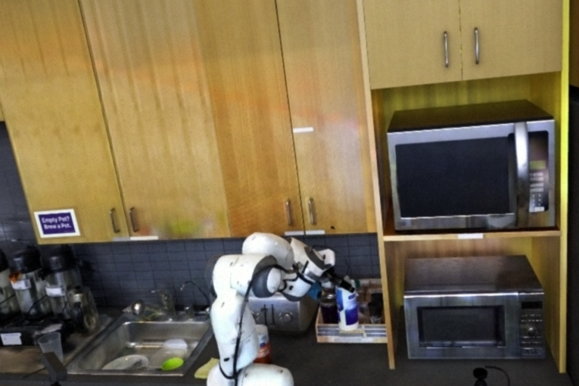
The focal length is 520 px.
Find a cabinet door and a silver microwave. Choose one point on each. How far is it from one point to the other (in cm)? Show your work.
Cabinet door: at (421, 21), depth ~ 156.1 cm
Silver microwave: at (490, 186), depth ~ 165.3 cm
Gap in the image plane ~ 55.0 cm
Depth gap = 165.3 - 156.1 = 9.2 cm
Straight-line distance = sqrt(gap in the image plane**2 + depth gap**2) = sqrt(55.0**2 + 9.2**2) = 55.8 cm
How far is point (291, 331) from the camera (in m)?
2.176
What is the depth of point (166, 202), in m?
2.110
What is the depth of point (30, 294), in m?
2.459
